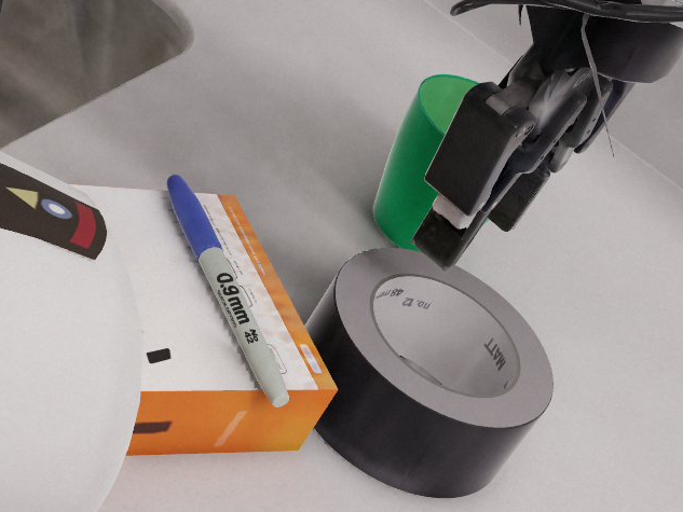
<question>Depth reading at the spot at pixel (x=485, y=430)?</question>
<answer>798 mm.</answer>
<question>Could you tell me how far apart the spot at pixel (x=485, y=430) and the spot at pixel (x=419, y=128) really are?</question>
<answer>194 mm.</answer>
<question>Depth estimate for the pen near (x=243, y=332), please.</question>
<answer>770 mm.</answer>
<question>In this picture, how far from the camera is the spot at pixel (x=419, y=128)?</question>
<answer>926 mm.</answer>
